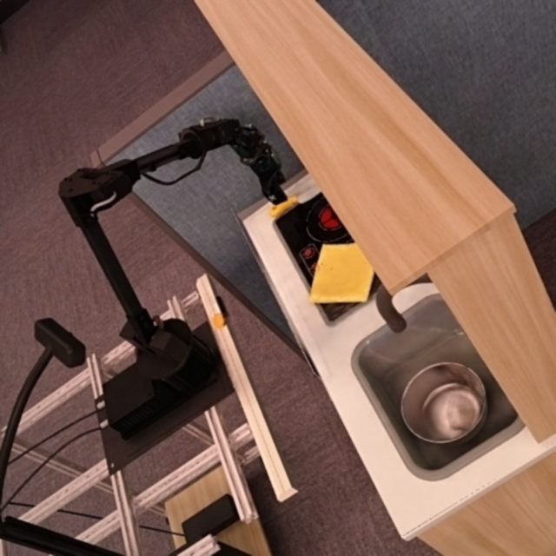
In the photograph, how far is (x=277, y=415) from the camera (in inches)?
72.46

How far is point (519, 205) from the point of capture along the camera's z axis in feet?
5.545

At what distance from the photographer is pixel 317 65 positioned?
72.5 centimetres

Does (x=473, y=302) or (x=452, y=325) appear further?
(x=452, y=325)

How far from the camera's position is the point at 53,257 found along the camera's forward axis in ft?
8.983

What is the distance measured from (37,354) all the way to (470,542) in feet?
6.108

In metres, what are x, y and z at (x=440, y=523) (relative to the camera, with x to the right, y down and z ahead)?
(0.210, 0.317, 0.906)

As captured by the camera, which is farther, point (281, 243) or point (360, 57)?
point (281, 243)

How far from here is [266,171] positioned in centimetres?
119.3

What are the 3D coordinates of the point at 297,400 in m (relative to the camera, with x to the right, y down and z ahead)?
(0.051, 0.319, 1.835)

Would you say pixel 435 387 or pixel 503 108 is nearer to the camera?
pixel 435 387

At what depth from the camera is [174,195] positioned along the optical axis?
132.6cm

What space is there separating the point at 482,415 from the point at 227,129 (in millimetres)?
574

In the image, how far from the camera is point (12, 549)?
205.7 cm

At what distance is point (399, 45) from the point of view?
1276 millimetres

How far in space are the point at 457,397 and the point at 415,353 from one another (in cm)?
9.7

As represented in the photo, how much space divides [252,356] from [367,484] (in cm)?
52.6
